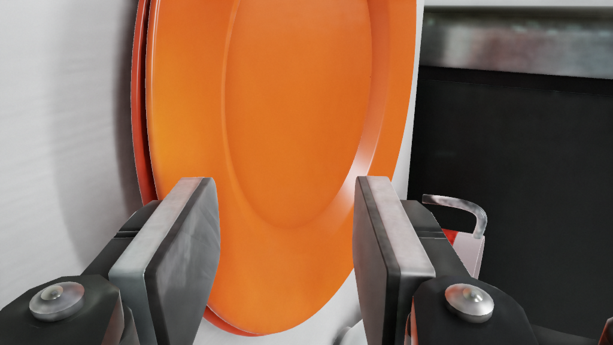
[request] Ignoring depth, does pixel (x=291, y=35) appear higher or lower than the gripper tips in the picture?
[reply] Higher
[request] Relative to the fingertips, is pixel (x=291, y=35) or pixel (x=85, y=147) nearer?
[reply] Pixel (x=85, y=147)
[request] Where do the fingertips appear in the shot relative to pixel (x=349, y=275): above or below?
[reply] Above
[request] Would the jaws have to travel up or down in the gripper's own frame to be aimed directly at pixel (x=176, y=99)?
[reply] Up
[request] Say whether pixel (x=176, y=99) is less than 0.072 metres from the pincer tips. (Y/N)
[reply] Y
